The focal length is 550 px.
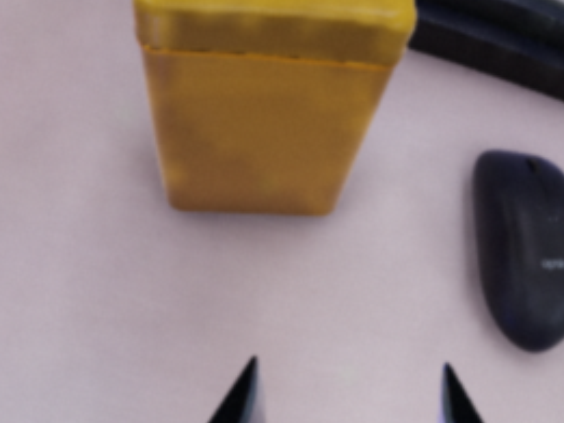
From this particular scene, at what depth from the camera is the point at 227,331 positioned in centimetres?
23.7

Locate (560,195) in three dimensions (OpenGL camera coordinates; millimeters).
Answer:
(135, 9, -244)

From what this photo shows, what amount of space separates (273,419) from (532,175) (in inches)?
6.63

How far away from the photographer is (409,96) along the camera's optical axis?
0.984 ft

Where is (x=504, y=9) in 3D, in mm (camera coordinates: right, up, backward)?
(123, 117, -282)

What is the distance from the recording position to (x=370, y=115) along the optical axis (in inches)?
7.46

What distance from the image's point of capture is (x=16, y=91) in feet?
0.912

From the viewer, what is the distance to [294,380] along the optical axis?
9.06 inches

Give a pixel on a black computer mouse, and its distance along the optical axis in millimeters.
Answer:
[528, 283], 223 millimeters

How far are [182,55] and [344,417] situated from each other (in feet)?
0.526

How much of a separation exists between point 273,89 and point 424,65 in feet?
0.552

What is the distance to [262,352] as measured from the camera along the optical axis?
9.22 inches

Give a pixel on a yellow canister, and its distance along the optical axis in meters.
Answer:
[249,137], 0.200 meters

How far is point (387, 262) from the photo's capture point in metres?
0.257

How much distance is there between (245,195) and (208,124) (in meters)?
0.056

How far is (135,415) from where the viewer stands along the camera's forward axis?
218mm
